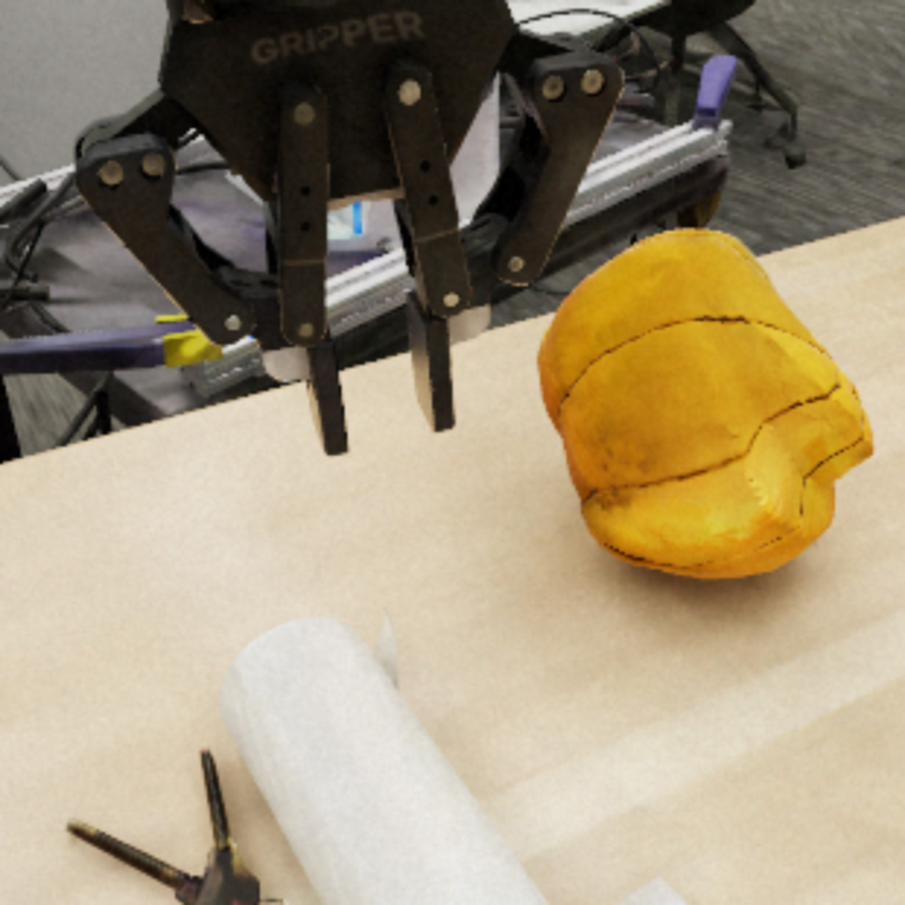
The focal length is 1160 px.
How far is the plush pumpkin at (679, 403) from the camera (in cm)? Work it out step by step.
Real size ≈ 13.2 cm
Opposite edges: (584, 279), (796, 556)
Size in pixels = √((796 − 584)² + (556 − 279)²) = 349 px
Depth = focal length × real size / size in pixels = 1160 × 13.2 / 349 = 43.9 cm
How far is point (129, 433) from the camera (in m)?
0.550
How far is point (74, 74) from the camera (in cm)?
106.3
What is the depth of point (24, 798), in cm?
39.1
